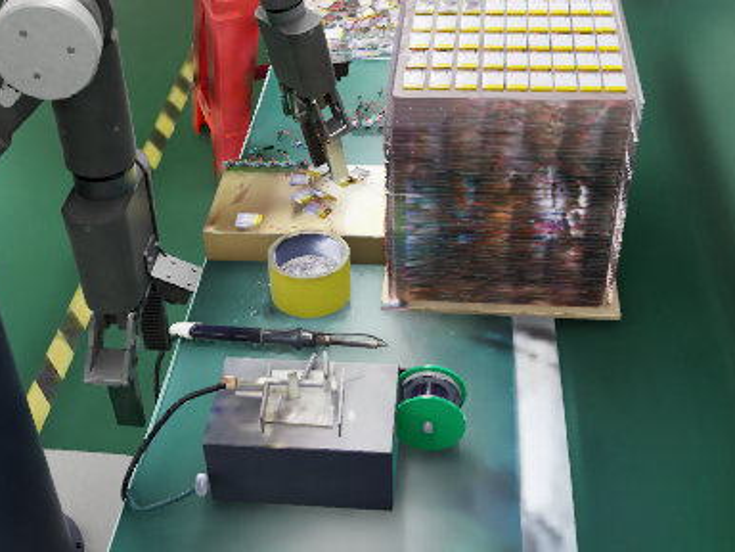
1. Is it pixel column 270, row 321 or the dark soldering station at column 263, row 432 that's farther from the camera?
Pixel column 270, row 321 is further away.
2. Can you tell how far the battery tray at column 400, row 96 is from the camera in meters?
Roughly 0.951 metres.
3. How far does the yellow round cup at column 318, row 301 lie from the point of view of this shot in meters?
I'd say 1.084 metres.
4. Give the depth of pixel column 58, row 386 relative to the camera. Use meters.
Pixel column 58, row 386 sits about 2.085 metres away.
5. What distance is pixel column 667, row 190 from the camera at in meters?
It's 1.284 metres away.
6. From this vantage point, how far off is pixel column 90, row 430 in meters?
Roughly 1.988 metres from the viewpoint.
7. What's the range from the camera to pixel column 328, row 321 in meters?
Close to 1.093 metres.
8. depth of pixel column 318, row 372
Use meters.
I'd estimate 0.912 metres.
